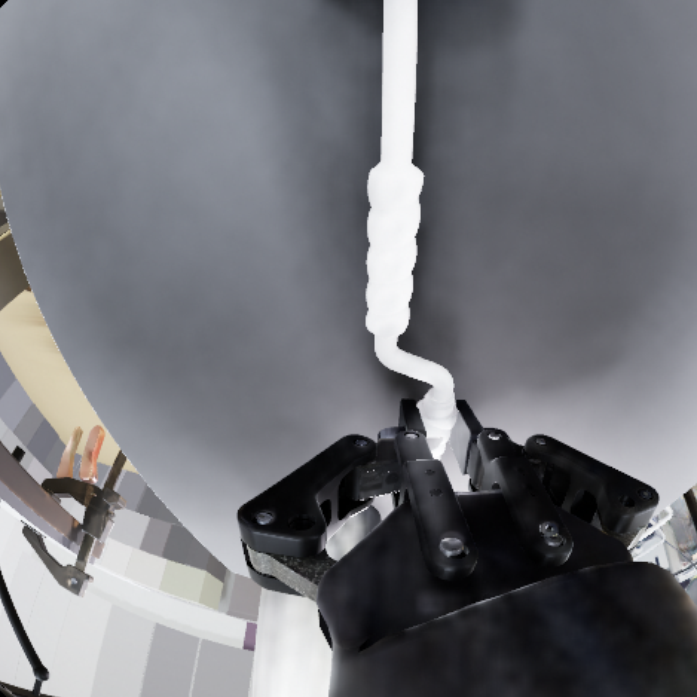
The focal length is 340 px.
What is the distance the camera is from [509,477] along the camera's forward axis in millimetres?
86

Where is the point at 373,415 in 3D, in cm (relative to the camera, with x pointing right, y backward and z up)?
(1.4, -18.3, -3.7)

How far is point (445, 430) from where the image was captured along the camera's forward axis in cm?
15.6

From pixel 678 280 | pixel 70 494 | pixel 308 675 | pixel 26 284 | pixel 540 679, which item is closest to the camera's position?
pixel 540 679

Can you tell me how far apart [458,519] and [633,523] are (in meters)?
0.060

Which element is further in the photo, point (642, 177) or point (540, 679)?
point (642, 177)

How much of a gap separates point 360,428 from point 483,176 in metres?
0.145

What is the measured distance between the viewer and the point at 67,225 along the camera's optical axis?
0.118m

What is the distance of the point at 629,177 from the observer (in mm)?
87

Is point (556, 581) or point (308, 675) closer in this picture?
point (556, 581)

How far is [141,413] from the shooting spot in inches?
8.19

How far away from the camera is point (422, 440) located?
0.118 meters

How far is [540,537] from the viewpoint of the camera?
2.43 inches

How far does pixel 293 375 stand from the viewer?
0.168 m

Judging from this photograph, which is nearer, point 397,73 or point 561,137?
point 397,73

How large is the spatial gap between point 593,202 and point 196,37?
15.5 cm

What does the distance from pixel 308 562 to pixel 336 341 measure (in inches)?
3.82

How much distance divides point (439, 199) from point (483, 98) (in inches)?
1.56

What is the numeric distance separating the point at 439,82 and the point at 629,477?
0.471 ft

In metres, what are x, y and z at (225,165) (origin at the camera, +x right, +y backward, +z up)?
(-0.044, -0.104, 0.065)

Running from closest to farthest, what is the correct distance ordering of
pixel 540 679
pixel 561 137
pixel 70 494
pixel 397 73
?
pixel 540 679, pixel 397 73, pixel 561 137, pixel 70 494

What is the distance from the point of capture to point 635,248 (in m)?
0.105

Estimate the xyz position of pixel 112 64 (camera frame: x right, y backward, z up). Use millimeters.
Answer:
(-90, -73, 107)
